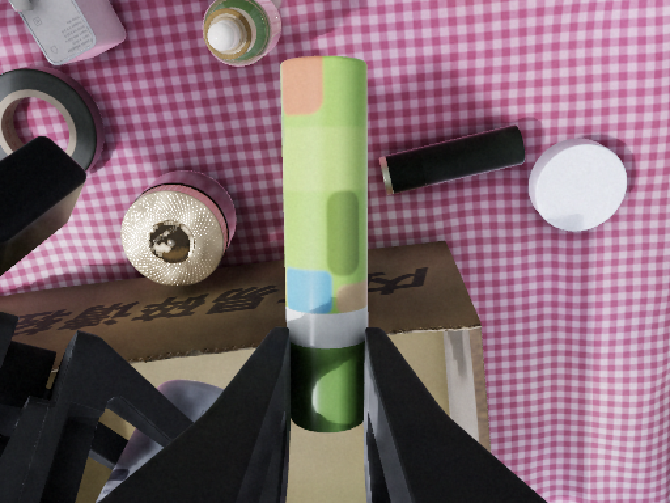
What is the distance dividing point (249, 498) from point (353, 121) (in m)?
0.06

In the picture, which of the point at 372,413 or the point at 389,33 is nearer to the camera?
the point at 372,413

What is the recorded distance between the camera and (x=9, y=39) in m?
0.33

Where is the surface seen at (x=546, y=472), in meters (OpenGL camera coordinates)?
(0.145, -0.151, -0.430)

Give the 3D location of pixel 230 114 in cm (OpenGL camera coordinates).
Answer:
(-5.6, 7.4, -33.9)

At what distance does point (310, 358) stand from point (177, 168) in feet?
0.88

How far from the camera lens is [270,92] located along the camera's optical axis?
0.34 m

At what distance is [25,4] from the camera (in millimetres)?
273

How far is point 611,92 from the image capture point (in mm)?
333

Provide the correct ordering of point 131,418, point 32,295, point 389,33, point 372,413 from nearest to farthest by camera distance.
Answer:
point 372,413 → point 131,418 → point 389,33 → point 32,295

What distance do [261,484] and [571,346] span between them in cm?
35.4

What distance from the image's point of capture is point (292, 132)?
0.10 metres

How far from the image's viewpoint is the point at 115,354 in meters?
0.18

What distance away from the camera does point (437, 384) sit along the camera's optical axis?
40.2cm

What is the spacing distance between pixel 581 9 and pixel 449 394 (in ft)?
0.77

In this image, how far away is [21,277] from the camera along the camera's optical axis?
37.9cm

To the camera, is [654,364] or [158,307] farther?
[654,364]
